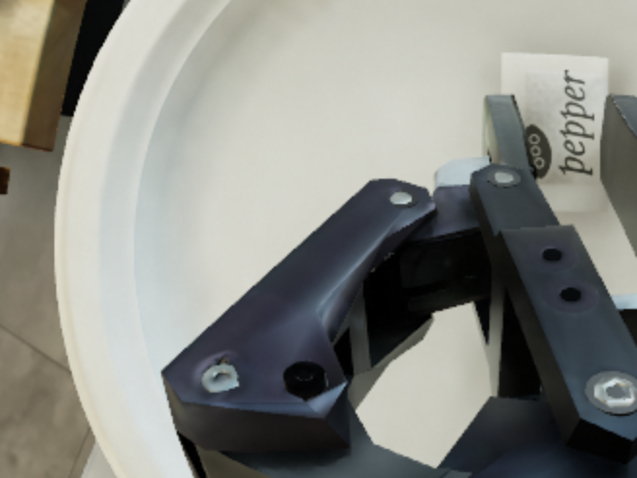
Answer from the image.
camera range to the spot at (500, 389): 0.116 m
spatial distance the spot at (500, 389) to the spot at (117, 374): 0.100 m
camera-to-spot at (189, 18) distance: 0.176 m
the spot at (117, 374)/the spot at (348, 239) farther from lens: the spot at (117, 374)
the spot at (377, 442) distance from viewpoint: 0.192 m
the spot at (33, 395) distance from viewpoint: 1.119 m
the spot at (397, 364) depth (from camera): 0.191 m
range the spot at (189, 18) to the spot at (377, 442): 0.117 m
